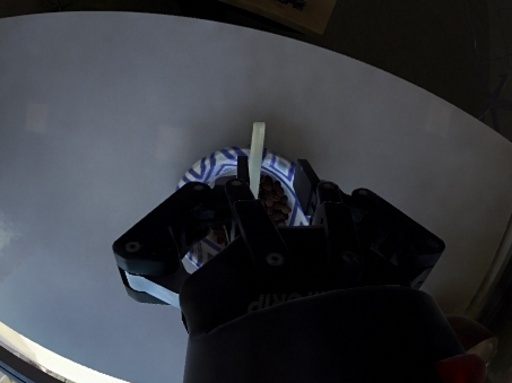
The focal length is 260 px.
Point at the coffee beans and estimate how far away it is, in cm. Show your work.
Pixel: (268, 185)
Edge pixels: (268, 198), (271, 176)
Size in pixels = √((271 − 268)² + (198 − 176)²) = 22 px
Real size ≈ 2.4 cm
Distance = focal length × real size ÷ size in pixels = 260 × 2.4 ÷ 22 = 28.4 cm
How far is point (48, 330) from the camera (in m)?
0.336
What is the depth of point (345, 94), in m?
0.264
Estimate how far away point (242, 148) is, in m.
0.236
